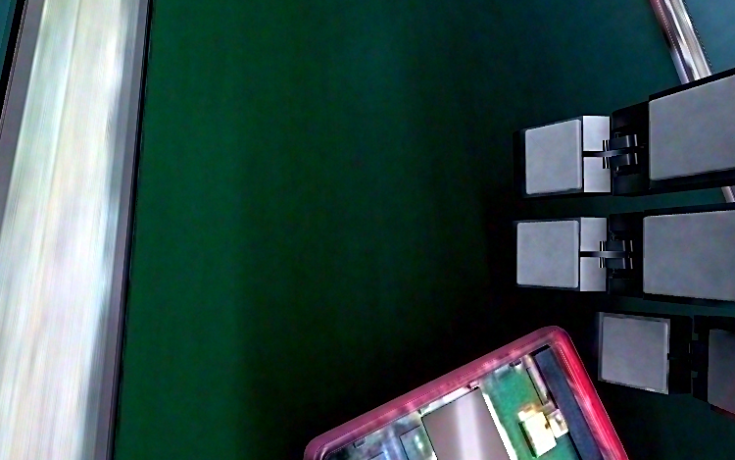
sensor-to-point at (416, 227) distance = 201mm
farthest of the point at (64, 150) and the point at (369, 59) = the point at (369, 59)
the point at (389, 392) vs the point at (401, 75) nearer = the point at (389, 392)
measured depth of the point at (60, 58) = 149mm
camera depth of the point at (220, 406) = 136mm
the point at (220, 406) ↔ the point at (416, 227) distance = 118mm
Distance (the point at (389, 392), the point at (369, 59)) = 170mm
